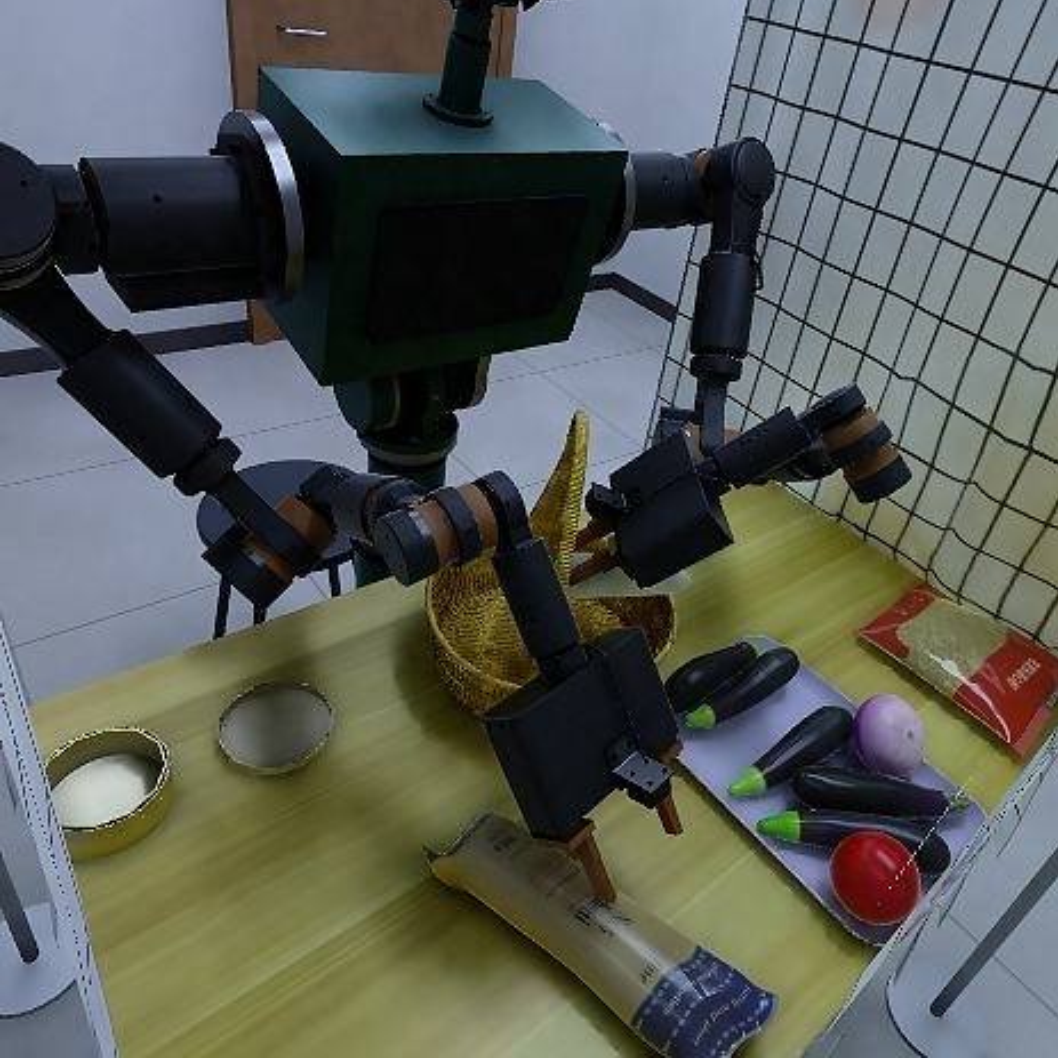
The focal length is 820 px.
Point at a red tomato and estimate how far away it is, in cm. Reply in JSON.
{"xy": [871, 864], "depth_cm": 65.1}
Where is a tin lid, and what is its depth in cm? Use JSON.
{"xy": [261, 732], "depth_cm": 74.1}
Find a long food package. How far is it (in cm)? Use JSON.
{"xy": [682, 995], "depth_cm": 56.7}
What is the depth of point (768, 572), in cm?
106.5
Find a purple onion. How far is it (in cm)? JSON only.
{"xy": [892, 746], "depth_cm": 78.0}
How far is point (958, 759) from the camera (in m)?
0.849
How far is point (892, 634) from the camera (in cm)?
95.7
